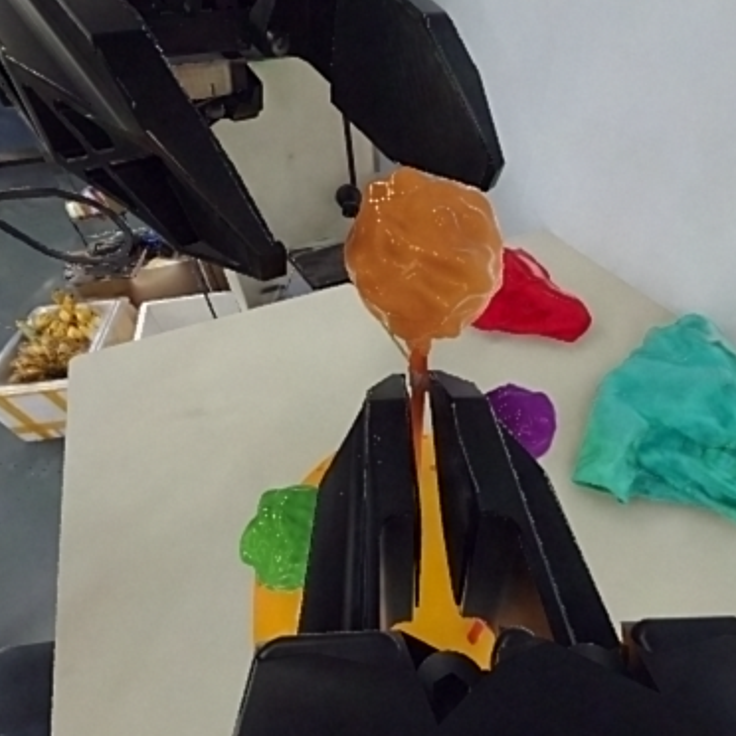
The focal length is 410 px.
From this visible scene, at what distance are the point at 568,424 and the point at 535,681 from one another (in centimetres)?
50.6

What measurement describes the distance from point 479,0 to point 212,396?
2.858ft

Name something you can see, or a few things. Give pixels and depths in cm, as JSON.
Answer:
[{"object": "orange lollipop", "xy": [402, 230], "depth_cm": 6.1}]

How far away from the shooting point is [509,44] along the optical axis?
764mm

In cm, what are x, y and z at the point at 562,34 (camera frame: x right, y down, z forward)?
(32.0, -52.2, 65.9)

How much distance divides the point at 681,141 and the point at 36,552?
1733 millimetres

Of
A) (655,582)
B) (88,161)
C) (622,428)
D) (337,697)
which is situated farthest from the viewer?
(622,428)

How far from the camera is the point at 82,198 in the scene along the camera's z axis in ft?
0.94

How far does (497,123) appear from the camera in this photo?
0.85 metres

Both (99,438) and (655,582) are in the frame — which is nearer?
(655,582)

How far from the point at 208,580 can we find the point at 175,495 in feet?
0.34

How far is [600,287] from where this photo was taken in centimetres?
65.9

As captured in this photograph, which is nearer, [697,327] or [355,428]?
[355,428]

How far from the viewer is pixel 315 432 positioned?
484 millimetres

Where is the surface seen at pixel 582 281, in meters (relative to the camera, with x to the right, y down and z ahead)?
(0.375, -0.139, 0.673)

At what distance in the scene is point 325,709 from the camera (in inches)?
0.87

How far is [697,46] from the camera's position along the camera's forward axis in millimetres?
490

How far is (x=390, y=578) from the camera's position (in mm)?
58
